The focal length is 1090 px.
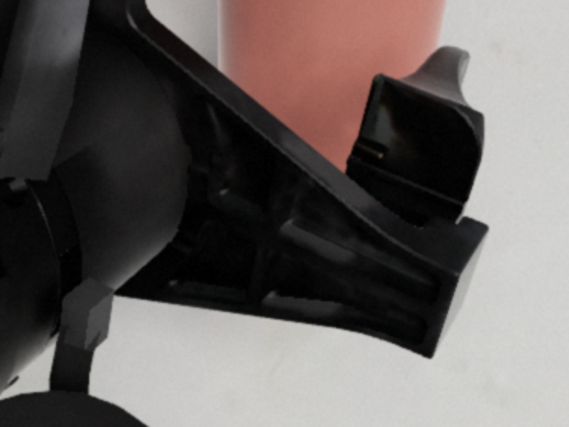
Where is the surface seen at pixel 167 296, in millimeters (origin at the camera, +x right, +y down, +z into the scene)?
(-24, 17, 221)

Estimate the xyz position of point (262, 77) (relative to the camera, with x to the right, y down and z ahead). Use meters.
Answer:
(-0.007, -0.040, 0.323)

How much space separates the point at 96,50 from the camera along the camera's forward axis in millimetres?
194

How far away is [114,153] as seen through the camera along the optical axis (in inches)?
7.31

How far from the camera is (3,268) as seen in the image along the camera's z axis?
0.554ft

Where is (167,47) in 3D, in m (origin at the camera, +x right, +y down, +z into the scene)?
(-0.021, -0.030, 0.197)

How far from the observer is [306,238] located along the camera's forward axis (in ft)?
0.666

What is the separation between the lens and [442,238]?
0.647 feet

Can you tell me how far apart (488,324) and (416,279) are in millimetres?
147

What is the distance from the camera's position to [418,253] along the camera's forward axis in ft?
0.628

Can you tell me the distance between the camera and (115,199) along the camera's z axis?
7.31 inches

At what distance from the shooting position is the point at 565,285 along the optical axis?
0.348 meters

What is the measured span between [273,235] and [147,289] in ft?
0.114

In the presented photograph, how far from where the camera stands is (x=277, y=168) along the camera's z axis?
0.196 meters

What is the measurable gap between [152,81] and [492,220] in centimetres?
19.0

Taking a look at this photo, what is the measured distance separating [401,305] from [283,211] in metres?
0.028
